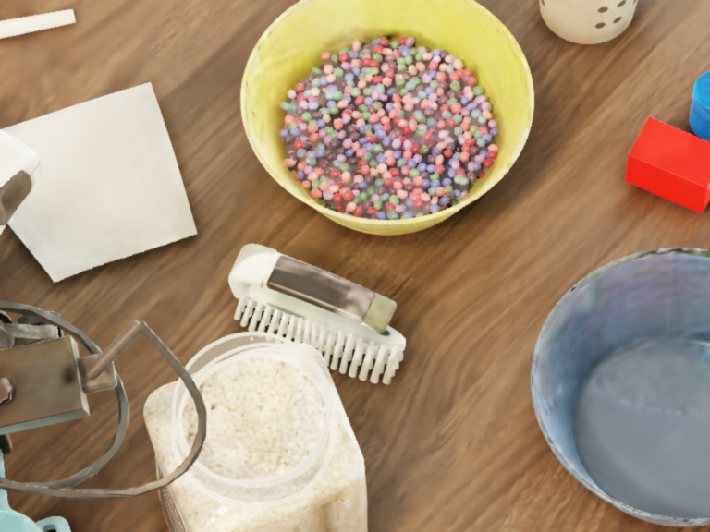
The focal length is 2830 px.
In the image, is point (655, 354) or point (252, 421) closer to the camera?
point (252, 421)

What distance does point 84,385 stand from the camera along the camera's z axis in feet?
4.610

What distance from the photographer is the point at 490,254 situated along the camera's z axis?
5.610 feet

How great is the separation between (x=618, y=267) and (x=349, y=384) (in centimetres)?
17.3

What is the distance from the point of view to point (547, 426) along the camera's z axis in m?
1.589

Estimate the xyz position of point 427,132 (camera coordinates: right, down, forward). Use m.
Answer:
(0.044, -0.081, 1.716)

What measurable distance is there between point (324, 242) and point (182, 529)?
9.61 inches

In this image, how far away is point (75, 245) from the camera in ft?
5.617

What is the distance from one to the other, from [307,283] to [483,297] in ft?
0.406

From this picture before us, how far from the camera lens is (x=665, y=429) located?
164.6 centimetres

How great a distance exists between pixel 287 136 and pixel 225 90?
0.251ft

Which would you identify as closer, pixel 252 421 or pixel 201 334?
pixel 252 421

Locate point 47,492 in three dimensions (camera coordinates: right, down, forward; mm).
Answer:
(-153, 113, 1415)

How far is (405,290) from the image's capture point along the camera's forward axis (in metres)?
1.699

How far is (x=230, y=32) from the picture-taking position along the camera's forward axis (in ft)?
5.884

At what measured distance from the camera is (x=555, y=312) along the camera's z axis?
1.615 metres

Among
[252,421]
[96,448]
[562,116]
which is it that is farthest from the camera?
[562,116]
